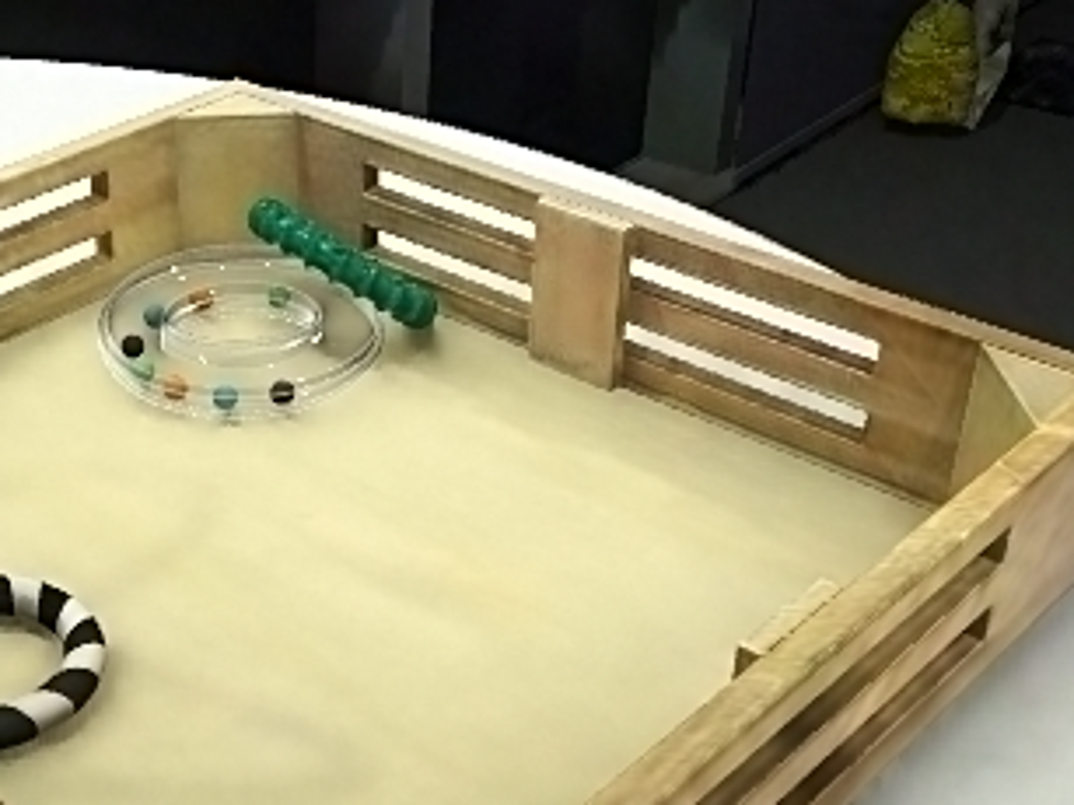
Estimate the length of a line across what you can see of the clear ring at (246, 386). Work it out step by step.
Physical size: about 8.2 cm
Edge pixels: (98, 332), (384, 332)
Apparent size = 384 - 98 = 286 px
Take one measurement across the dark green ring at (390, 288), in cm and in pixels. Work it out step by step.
Physical size: about 6.3 cm
Edge pixels: (251, 210), (433, 319)
Apparent size = sqrt((433 - 251)^2 + (319 - 210)^2) = 212 px
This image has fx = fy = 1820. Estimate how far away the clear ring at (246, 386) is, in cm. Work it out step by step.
Depth = focal length * physical size / apparent size = 1820 * 8.2 / 286 = 52.2 cm
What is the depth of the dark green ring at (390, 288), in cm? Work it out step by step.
Depth = focal length * physical size / apparent size = 1820 * 6.3 / 212 = 54.1 cm
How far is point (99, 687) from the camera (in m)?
0.415
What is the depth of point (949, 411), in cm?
45.3
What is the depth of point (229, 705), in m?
0.409
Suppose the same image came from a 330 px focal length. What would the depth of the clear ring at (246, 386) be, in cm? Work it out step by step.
Depth = focal length * physical size / apparent size = 330 * 8.2 / 286 = 9.5 cm
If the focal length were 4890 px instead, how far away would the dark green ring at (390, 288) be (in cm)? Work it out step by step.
Depth = focal length * physical size / apparent size = 4890 * 6.3 / 212 = 145.3 cm
